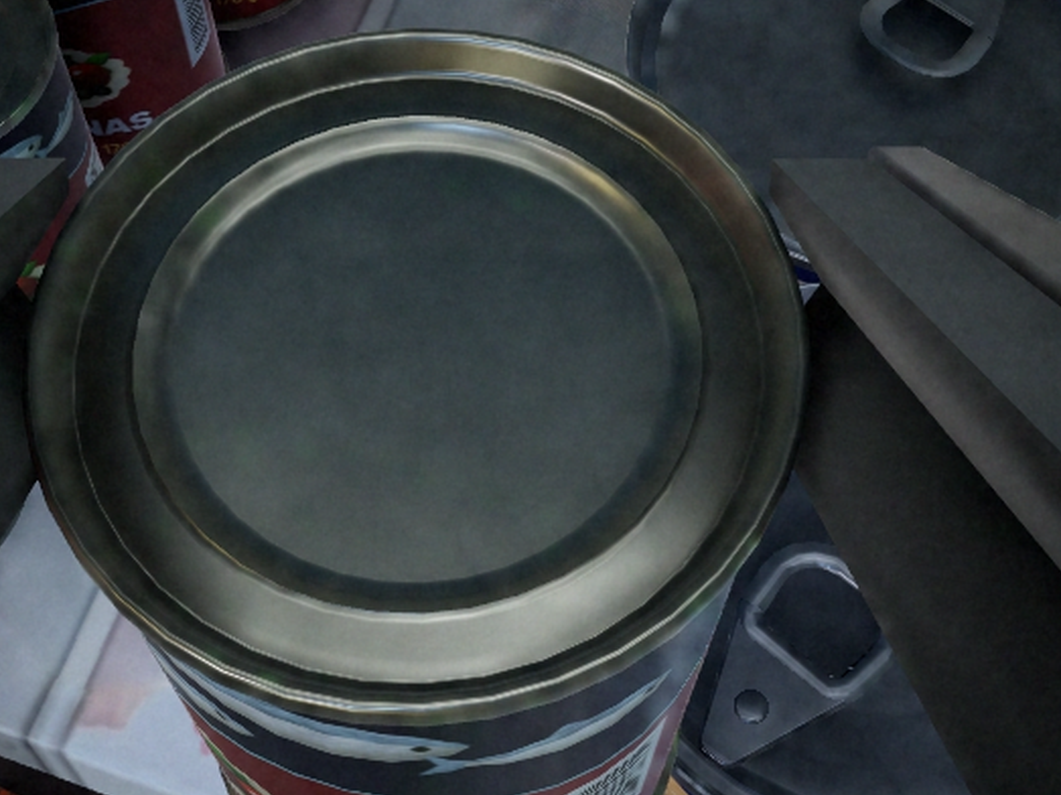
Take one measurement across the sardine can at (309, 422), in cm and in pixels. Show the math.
Actual size ≈ 5.3 cm
Endpoints: (24, 422), (804, 422)
Size in the image = 804 − 24 = 780 px
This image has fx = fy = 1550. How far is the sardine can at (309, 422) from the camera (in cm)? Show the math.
Depth = focal length × actual size / size in the image = 1550 × 5.3 / 780 = 10.5 cm
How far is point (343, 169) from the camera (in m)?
0.12
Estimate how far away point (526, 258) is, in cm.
11.5
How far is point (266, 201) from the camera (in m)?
0.12
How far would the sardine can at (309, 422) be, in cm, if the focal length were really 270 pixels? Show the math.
Depth = focal length × actual size / size in the image = 270 × 5.3 / 780 = 1.8 cm
